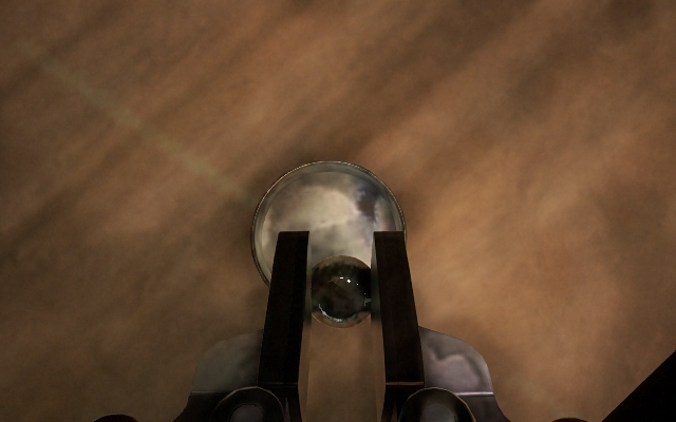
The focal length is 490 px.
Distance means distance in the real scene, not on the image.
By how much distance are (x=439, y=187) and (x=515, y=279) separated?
0.04m

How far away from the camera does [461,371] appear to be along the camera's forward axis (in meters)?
0.09

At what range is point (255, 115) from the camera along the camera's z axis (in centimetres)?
15.7

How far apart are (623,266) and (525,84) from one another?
0.07 metres

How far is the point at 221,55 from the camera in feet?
0.53

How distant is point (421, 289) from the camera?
15.0 centimetres

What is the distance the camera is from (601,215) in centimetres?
15.2

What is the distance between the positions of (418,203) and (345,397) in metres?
0.06

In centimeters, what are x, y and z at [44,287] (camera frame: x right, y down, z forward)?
(-9.1, 2.4, 15.1)

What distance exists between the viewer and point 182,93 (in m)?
0.16

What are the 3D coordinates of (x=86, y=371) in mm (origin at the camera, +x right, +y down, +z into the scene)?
(-76, 49, 148)

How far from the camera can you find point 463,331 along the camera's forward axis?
14.8 centimetres

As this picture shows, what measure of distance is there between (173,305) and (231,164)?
0.156 ft

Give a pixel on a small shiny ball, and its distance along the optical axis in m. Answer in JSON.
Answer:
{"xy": [339, 273], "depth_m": 0.114}

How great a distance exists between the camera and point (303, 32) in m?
0.16
